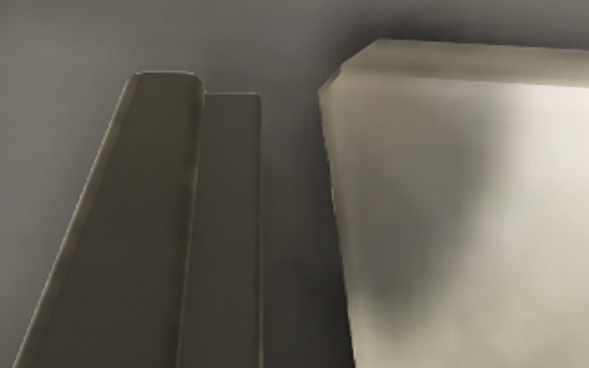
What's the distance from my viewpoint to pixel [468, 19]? Depth: 108 millimetres.
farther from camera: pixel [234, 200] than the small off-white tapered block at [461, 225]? no
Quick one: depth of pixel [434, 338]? Approximately 100 millimetres.
